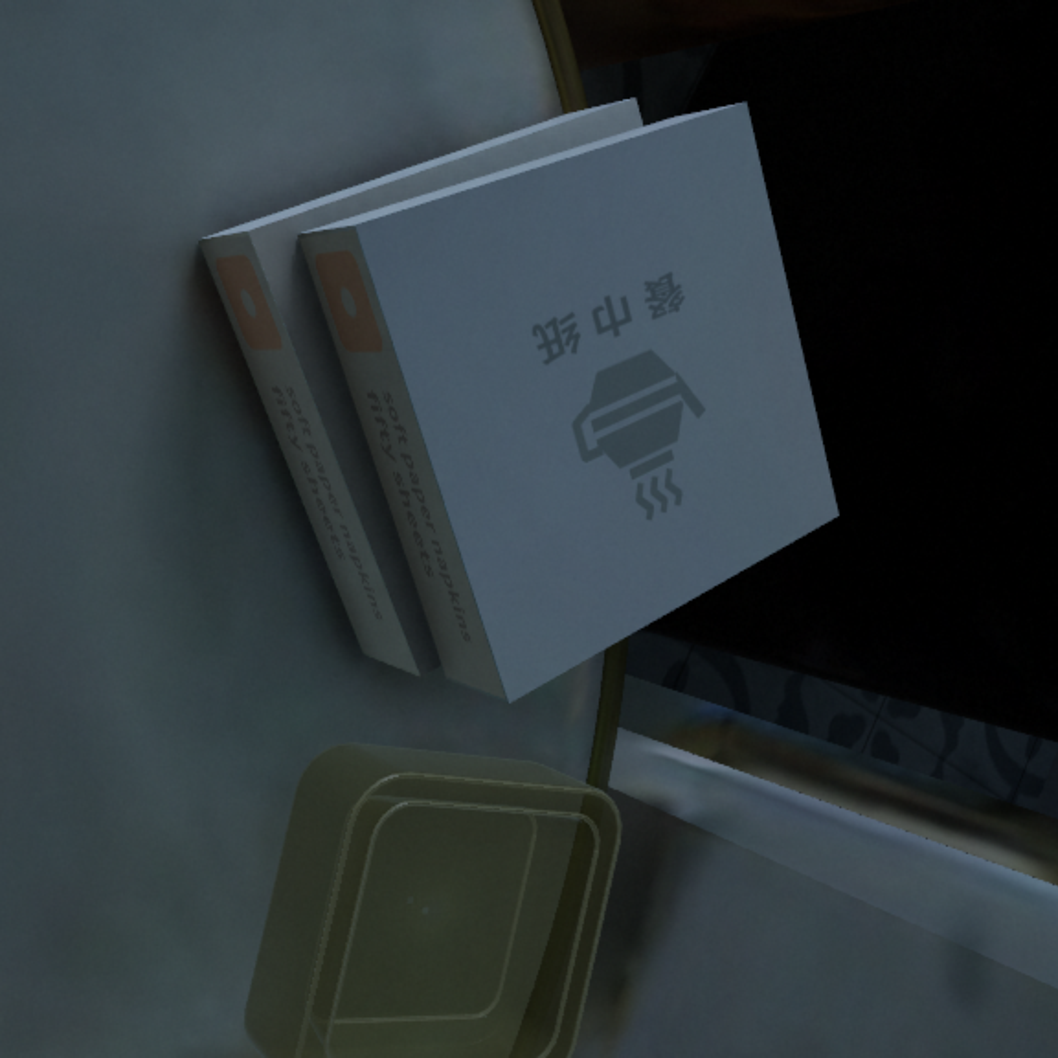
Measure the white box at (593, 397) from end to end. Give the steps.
True size ~ 11.9 cm
Edge pixels: (521, 165), (661, 616)
Size in the image = sqrt((661 - 521)**2 + (616 - 165)**2) = 472 px
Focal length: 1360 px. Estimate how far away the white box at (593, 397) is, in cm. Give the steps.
Depth = focal length * true size / size in the image = 1360 * 11.9 / 472 = 34.3 cm
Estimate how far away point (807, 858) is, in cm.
41.7
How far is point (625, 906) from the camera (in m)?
0.451
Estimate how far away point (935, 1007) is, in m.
0.356
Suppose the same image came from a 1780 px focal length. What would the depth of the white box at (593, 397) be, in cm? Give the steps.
Depth = focal length * true size / size in the image = 1780 * 11.9 / 472 = 44.9 cm
